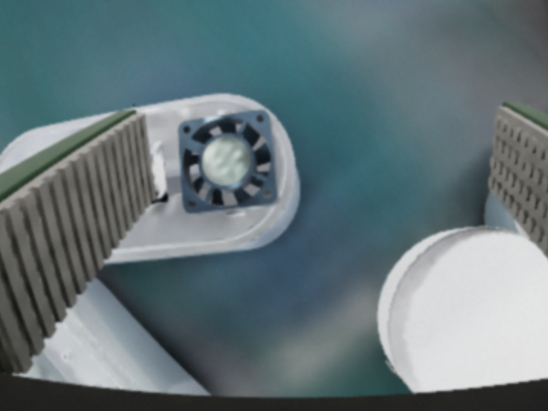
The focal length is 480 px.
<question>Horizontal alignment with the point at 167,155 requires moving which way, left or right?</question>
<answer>left</answer>
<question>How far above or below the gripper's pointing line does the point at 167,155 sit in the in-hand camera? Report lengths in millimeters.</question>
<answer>A correction of 26 mm down.</answer>
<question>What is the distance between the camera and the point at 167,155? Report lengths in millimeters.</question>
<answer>Maybe 197 mm.</answer>
